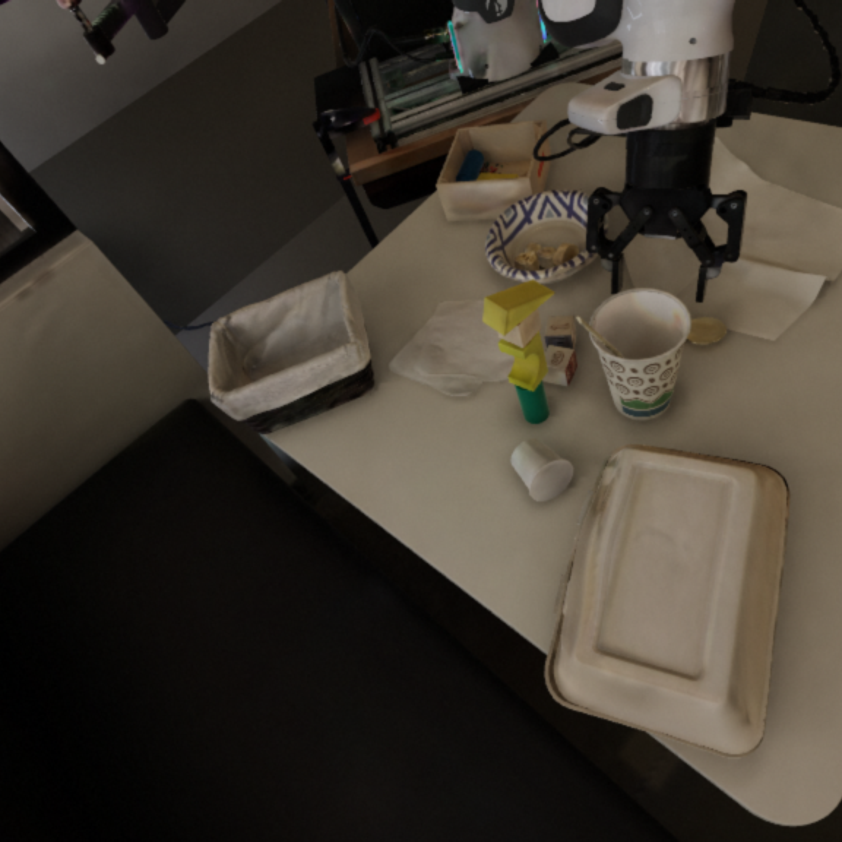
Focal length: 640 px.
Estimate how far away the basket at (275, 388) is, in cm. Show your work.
Physical size ≈ 18.6 cm
Edges: (209, 389), (365, 327)
Size in pixels = sqrt((365 - 209)^2 + (389 - 327)^2) = 168 px
Distance = focal length * physical size / size in pixels = 640 * 18.6 / 168 = 70.9 cm
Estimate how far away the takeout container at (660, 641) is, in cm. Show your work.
Physical size ≈ 21.6 cm
Edges: (650, 732), (690, 451)
Size in pixels = sqrt((690 - 650)^2 + (732 - 451)^2) = 284 px
Distance = focal length * physical size / size in pixels = 640 * 21.6 / 284 = 48.7 cm
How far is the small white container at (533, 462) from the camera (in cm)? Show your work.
Physical size ≈ 6.1 cm
Edges: (517, 446), (562, 491)
Size in pixels = sqrt((562 - 517)^2 + (491 - 446)^2) = 64 px
Distance = focal length * physical size / size in pixels = 640 * 6.1 / 64 = 61.0 cm
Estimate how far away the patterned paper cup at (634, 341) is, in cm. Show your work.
Physical size ≈ 12.7 cm
Edges: (616, 408), (650, 288)
Size in pixels = sqrt((650 - 616)^2 + (408 - 288)^2) = 125 px
Distance = focal length * physical size / size in pixels = 640 * 12.7 / 125 = 65.0 cm
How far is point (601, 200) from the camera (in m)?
0.61
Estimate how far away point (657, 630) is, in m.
0.46
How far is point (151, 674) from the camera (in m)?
0.91
